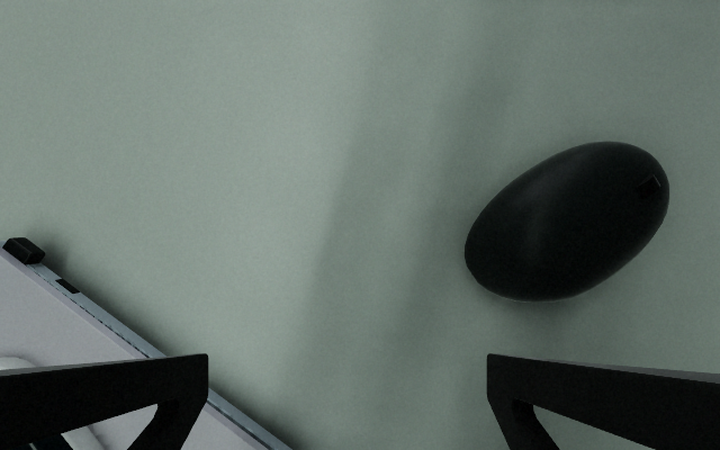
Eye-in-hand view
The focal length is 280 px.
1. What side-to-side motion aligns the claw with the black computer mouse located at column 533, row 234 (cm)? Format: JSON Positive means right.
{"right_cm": 7.7}
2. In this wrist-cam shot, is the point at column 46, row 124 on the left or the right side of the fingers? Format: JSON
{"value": "left"}
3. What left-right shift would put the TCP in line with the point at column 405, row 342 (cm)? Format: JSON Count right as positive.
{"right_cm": 2.8}
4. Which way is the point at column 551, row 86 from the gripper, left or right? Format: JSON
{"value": "right"}
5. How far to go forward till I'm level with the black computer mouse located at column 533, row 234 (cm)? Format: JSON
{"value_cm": 3.1}
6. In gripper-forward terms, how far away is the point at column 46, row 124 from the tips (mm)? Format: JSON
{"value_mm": 63}
